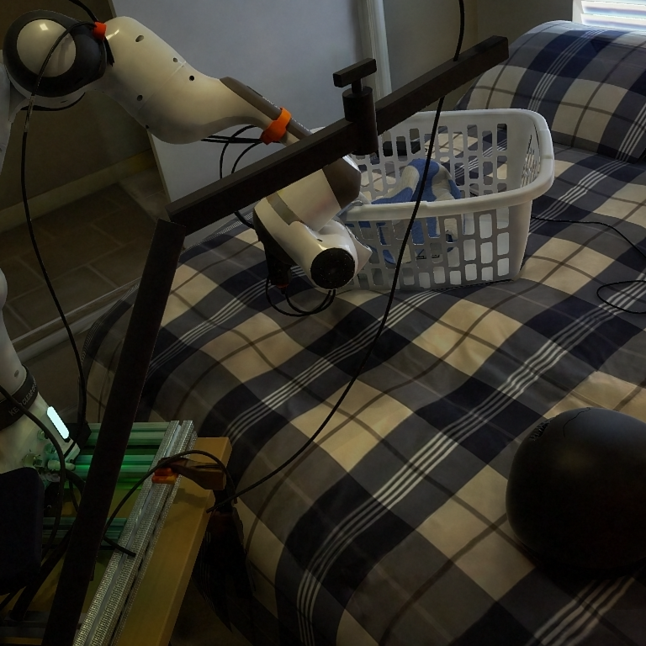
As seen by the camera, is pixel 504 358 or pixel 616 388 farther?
pixel 504 358

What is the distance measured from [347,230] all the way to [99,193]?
2064 mm

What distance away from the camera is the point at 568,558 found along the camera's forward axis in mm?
926

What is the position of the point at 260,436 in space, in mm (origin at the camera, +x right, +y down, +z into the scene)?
(-108, 197, 1269)

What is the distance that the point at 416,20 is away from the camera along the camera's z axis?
2.725m

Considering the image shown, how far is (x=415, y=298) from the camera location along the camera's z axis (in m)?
1.531

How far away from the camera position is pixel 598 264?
1.520m

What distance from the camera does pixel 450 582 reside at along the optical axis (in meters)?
0.993

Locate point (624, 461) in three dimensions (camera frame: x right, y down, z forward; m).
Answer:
(0.370, 0.170, 0.900)

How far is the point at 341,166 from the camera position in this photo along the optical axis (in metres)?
1.066

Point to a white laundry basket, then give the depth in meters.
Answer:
(507, 221), 1.747 meters

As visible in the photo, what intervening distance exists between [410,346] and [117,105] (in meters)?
2.066

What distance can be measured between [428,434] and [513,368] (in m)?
0.224

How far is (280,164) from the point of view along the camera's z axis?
2.257 ft

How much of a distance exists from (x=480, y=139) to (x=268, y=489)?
3.142ft

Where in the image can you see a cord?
[173, 457]

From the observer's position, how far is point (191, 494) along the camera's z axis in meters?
1.115

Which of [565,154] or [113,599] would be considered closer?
[113,599]

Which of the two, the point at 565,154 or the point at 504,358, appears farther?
the point at 565,154
